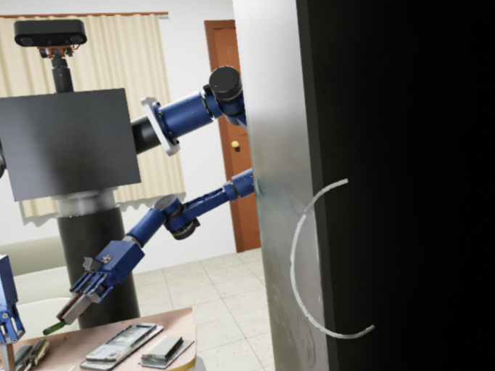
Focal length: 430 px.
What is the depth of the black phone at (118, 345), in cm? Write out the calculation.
Real size ≈ 12.8 cm
Endpoints: (96, 361), (151, 323)
Size in the image = √((151 - 96)² + (361 - 323)²) = 67 px
Depth = focal length × real size / size in the image = 430 × 12.8 / 67 = 82.1 cm
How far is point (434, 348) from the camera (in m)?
0.681
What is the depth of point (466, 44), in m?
0.635
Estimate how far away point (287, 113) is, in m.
0.644
